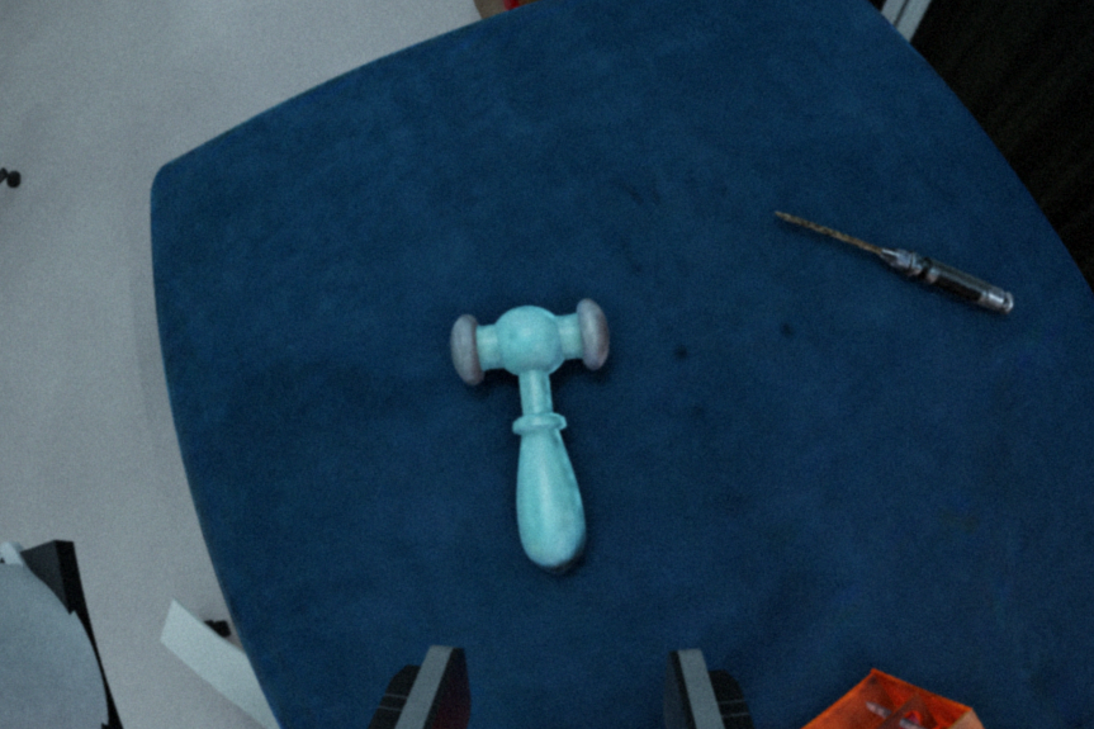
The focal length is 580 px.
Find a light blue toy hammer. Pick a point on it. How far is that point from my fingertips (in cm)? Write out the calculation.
Where the fingertips would meet: pixel (565, 694), depth ≈ 10.8 cm
Light blue toy hammer: pixel (550, 483), depth ≈ 25.1 cm
Ahead = object depth - fingertip depth = 25.1 - 10.8 = 14.3 cm
Right of the fingertips ≈ -1.2 cm
Down from the fingertips ≈ -0.8 cm
Distance = √(ahead² + right² + down²) = √(14.3² + (-1.2)² + (-0.8)²) = 14.4 cm
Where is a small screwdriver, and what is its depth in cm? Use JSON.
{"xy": [931, 266], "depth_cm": 30.6}
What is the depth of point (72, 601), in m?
0.23
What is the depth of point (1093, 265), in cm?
40.7
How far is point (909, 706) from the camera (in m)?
0.19
